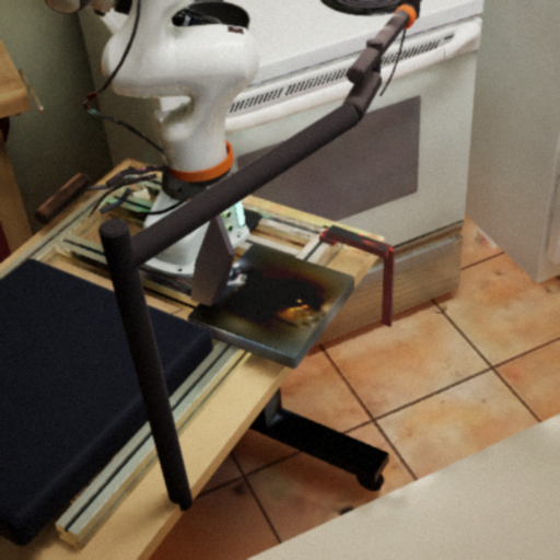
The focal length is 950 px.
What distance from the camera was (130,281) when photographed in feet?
3.404

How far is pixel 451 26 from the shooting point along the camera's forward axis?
2.062 metres

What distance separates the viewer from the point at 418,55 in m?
2.061

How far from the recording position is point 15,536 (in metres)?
1.224

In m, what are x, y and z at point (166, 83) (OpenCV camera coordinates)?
(-0.180, -0.312, 1.502)

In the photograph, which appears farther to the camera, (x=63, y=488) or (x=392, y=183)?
(x=392, y=183)

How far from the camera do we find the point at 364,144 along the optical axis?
2.161 metres

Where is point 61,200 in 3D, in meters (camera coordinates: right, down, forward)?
(-0.421, -0.153, 1.825)

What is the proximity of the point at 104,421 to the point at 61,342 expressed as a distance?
19.3 cm

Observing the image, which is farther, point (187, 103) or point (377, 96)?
point (377, 96)

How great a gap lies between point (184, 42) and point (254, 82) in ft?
1.458

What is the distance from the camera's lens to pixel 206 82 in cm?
150.1

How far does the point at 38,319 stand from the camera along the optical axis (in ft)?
4.984

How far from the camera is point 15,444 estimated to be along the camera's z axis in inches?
51.60

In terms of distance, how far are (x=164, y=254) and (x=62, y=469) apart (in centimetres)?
49.7

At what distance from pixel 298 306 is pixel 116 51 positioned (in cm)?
49.6

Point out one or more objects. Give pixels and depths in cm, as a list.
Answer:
- flat square dark panel (259, 299): 154.6 cm
- dark grey block (218, 249): 145.9 cm

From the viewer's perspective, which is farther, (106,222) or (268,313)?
(268,313)
